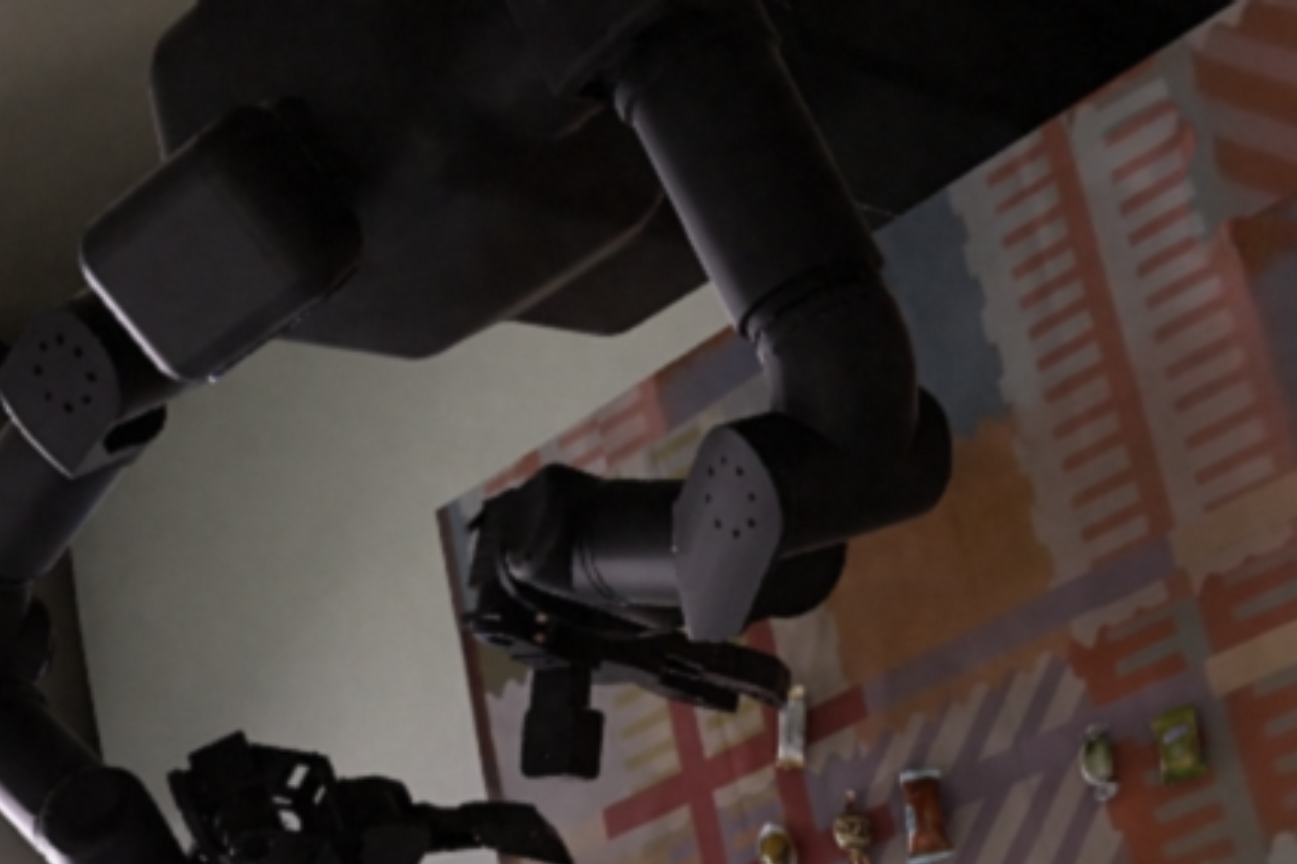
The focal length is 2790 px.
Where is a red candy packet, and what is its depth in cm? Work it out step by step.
Pixel: (928, 826)
Opposite edges: (922, 770), (932, 860)
Span in the image = √((932 − 922)² + (860 − 770)²) = 91 px
Real span ≈ 6.2 cm
Depth = focal length × real span ÷ span in the image = 2790 × 6.2 ÷ 91 = 190.1 cm
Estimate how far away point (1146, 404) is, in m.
1.796
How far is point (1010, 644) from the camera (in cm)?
186.4
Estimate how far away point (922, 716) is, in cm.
191.7
